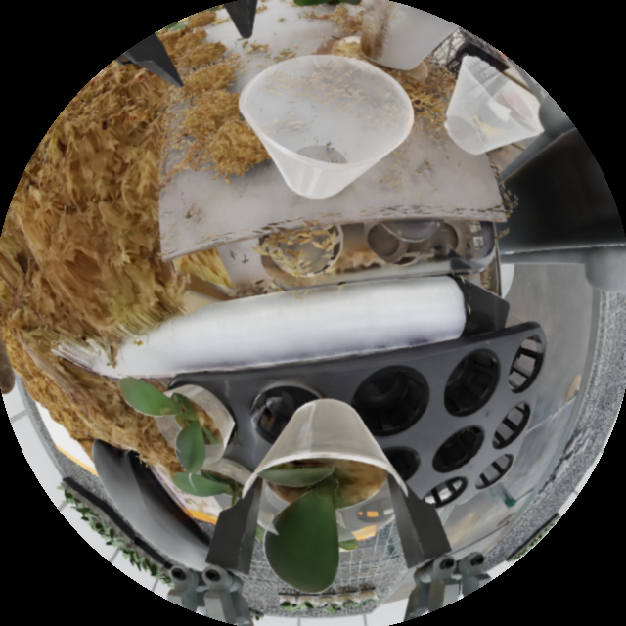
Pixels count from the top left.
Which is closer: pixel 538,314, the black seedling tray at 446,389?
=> black seedling tray at 446,389
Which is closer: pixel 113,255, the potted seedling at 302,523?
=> potted seedling at 302,523
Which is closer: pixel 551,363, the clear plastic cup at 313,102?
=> clear plastic cup at 313,102
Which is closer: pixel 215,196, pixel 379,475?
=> pixel 379,475
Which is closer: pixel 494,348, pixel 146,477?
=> pixel 494,348
